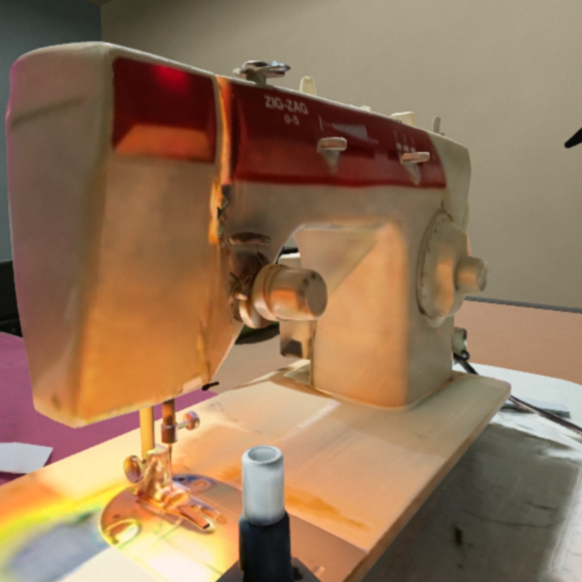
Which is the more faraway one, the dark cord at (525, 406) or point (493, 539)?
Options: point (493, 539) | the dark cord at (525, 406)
the dark cord at (525, 406)
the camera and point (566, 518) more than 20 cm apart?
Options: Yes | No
Yes
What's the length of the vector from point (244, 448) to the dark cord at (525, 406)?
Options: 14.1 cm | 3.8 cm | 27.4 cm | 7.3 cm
27.4 cm
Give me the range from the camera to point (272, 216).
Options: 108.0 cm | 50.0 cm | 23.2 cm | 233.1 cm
23.2 cm
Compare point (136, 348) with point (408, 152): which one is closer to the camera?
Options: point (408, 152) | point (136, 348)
point (136, 348)
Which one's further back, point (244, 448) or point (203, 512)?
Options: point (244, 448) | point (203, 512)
point (244, 448)
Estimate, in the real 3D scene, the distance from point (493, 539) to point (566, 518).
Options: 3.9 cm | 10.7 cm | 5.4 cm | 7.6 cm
5.4 cm
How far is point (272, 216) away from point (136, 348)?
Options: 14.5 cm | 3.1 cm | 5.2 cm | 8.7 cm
8.7 cm
